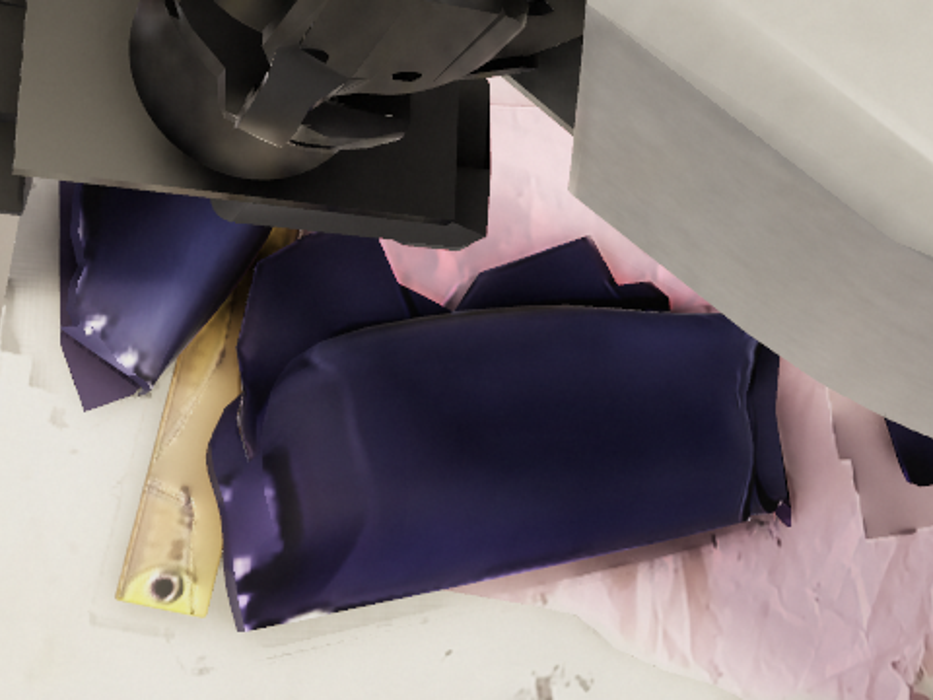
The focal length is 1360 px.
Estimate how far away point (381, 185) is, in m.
0.324
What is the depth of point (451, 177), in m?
0.330
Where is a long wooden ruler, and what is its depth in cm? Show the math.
Pixel: (156, 549)
Edge pixels: (159, 610), (241, 280)
Span in pixels = sqrt((241 - 159)^2 + (610 - 280)^2) = 340 px
Real span ≈ 10.8 cm
Distance = focal length * real span / span in pixels = 1360 * 10.8 / 340 = 43.2 cm
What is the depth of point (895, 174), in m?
0.148
